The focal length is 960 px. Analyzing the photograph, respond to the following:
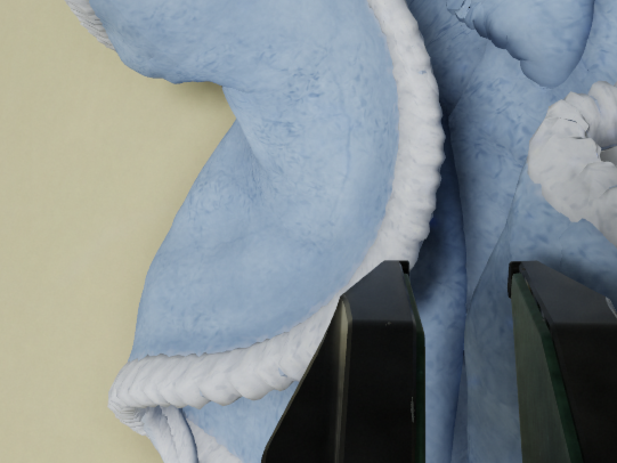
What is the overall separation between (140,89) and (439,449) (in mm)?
130

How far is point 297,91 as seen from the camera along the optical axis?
191mm

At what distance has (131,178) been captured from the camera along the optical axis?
252 millimetres

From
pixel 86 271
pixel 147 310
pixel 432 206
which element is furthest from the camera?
pixel 86 271

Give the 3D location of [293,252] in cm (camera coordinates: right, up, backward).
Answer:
(-0.3, -0.4, -18.3)

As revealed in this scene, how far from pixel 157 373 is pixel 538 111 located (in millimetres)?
86

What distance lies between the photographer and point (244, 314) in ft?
0.589

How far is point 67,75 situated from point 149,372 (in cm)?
12.3

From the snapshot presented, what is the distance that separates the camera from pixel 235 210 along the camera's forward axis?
0.669 ft

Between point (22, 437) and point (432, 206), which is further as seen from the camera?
point (22, 437)

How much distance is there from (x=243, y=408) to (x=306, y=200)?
0.055 meters

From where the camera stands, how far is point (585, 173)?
0.133 metres

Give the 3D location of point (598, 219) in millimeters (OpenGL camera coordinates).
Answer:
(40, 2, -130)

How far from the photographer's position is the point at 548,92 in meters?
0.176

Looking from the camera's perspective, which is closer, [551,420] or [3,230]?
[551,420]

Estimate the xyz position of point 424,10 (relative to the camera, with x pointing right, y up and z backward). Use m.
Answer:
(0.023, 0.044, -0.191)

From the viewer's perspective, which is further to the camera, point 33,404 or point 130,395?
point 33,404

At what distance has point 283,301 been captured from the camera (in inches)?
6.89

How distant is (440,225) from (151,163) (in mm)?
94

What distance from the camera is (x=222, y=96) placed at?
0.240 metres

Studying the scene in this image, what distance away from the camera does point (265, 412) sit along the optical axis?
0.689ft

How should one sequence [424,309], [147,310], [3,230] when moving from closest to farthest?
[424,309] < [147,310] < [3,230]
